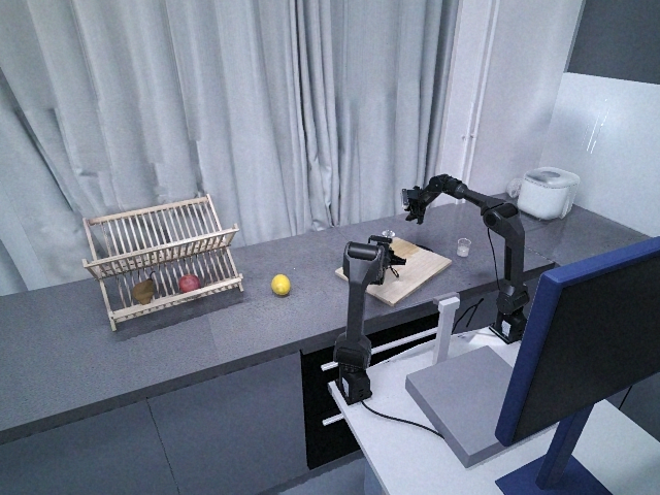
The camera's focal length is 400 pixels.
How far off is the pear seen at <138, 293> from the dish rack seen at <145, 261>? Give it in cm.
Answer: 12 cm
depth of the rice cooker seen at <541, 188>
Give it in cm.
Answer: 184 cm
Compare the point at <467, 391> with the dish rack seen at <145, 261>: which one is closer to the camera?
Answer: the point at <467, 391>
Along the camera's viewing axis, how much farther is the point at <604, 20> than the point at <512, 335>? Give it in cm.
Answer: 89 cm
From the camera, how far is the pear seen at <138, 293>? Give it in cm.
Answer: 128 cm
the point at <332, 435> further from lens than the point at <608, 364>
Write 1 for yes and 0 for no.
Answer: 1
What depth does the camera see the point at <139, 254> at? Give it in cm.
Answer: 116 cm
